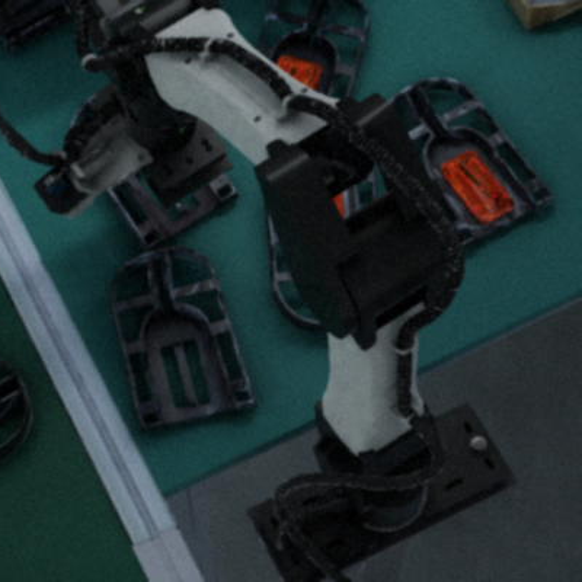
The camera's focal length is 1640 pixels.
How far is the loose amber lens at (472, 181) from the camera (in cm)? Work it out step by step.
Actual size ~ 7.0 cm
Edges: (454, 157), (500, 216)
Size in the image = sqrt((500 - 454)**2 + (216 - 157)**2) = 75 px
Distance = focal length * actual size / size in the image = 1640 * 7.0 / 75 = 153.1 cm
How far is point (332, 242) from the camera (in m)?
0.988
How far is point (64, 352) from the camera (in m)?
1.451
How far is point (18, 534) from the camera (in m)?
1.388
